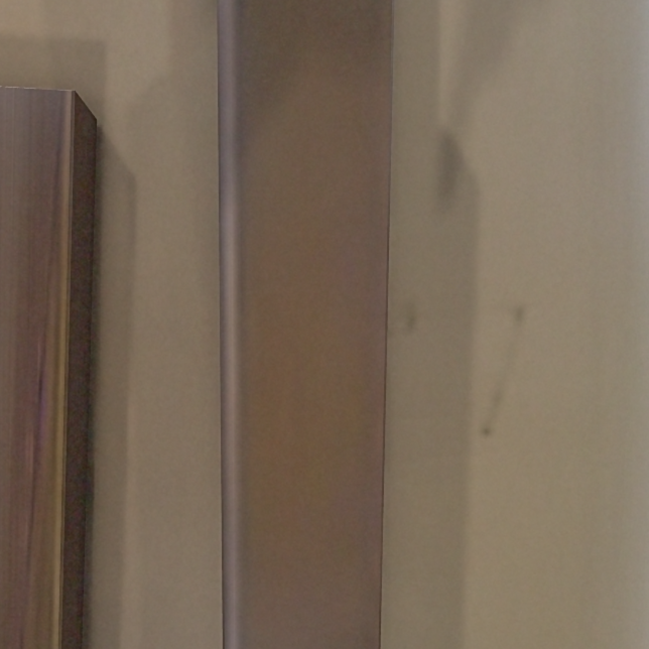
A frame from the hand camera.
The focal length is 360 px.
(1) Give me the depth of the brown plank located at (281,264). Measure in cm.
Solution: 11.5 centimeters
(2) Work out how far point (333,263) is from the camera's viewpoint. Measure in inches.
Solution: 4.6 inches
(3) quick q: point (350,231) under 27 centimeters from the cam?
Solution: Yep
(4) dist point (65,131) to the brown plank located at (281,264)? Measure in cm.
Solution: 11.3 centimeters
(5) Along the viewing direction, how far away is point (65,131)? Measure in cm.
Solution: 15.2 centimeters
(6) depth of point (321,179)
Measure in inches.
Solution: 4.7 inches
